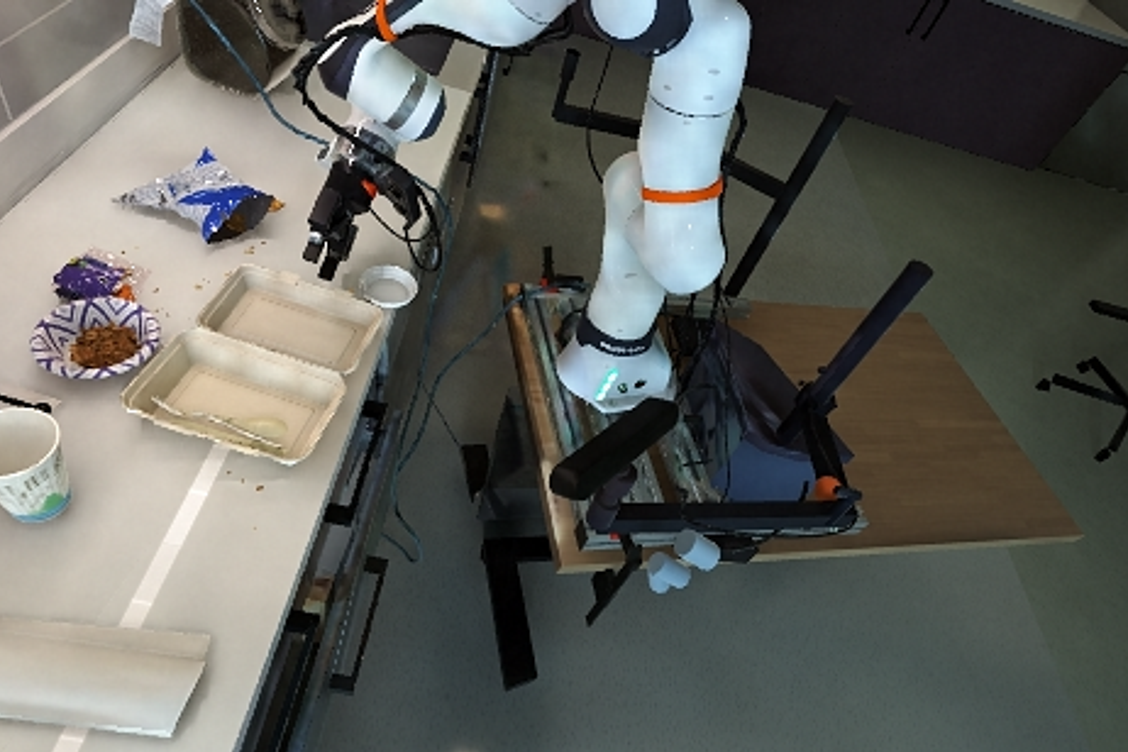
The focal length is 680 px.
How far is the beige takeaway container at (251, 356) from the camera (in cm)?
93.3
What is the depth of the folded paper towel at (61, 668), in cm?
65.4
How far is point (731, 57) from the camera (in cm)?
76.2
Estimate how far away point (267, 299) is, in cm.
103.2
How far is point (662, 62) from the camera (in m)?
0.786
